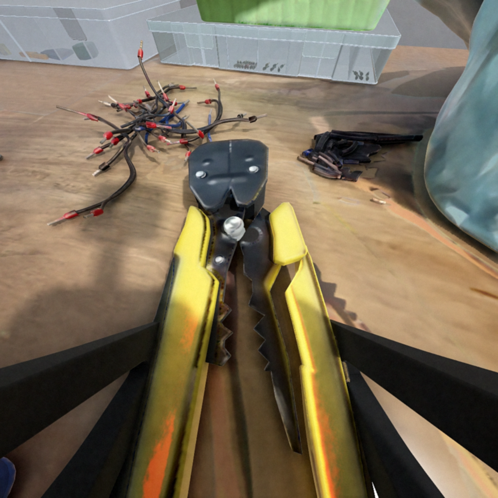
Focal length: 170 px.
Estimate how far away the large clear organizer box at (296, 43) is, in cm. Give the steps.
Physical size ≈ 32.5 cm
Opposite edges: (155, 41), (395, 46)
Size in the image = √((395 - 155)² + (46 - 41)²) = 240 px
Distance = focal length × physical size / size in the image = 170 × 32.5 / 240 = 23.0 cm
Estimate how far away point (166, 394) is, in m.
0.05
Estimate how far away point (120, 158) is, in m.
0.14
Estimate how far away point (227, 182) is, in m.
0.09
